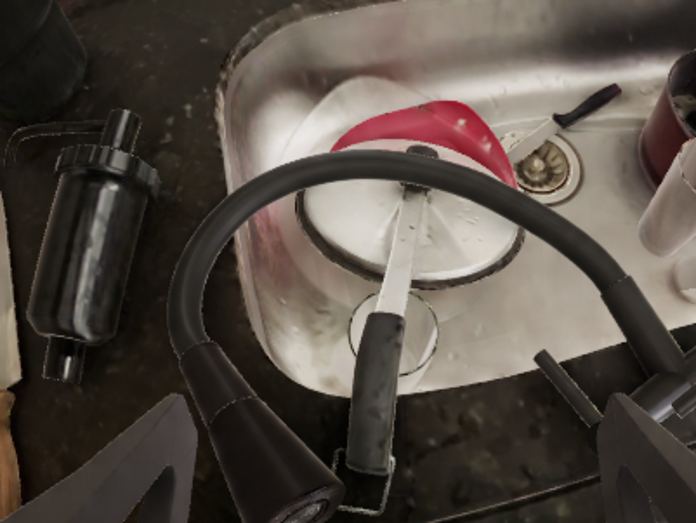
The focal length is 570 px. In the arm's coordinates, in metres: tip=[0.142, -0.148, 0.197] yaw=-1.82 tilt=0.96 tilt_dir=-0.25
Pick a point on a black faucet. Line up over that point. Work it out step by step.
Black faucet: pixel (210, 381)
Spot straight below the gripper: (399, 458)
Error right in the image: about -0.092 m
Error up in the image: about 0.032 m
Image right, in the arm's axes = (cos(yaw), sin(yaw)) = (cos(-1.82), sin(-1.82)) = (-0.247, -0.969)
Image up, in the arm's axes = (-sin(yaw), cos(yaw)) = (0.969, -0.247)
Move = error right * image right + error up * image up = -0.092 * (-0.247, -0.969) + 0.032 * (0.969, -0.247) = (0.054, 0.081) m
Goal = tip + move = (0.142, -0.148) + (0.054, 0.081) = (0.196, -0.067) m
Length of the move = sqrt(0.054^2 + 0.081^2) = 0.097 m
Already lined up (within 0.02 m)? 0.097 >= 0.02, so no
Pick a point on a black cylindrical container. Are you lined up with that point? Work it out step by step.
Black cylindrical container: pixel (85, 242)
Spot straight below the gripper: (399, 458)
Error right in the image: about -0.177 m
Error up in the image: about 0.109 m
Image right, in the arm's axes = (cos(yaw), sin(yaw)) = (cos(-1.82), sin(-1.82)) = (-0.247, -0.969)
Image up, in the arm's axes = (-sin(yaw), cos(yaw)) = (0.969, -0.247)
Move = error right * image right + error up * image up = -0.177 * (-0.247, -0.969) + 0.109 * (0.969, -0.247) = (0.149, 0.145) m
Goal = tip + move = (0.142, -0.148) + (0.149, 0.145) = (0.291, -0.003) m
Length of the move = sqrt(0.149^2 + 0.145^2) = 0.208 m
Lined up (within 0.02 m)? 0.208 >= 0.02, so no
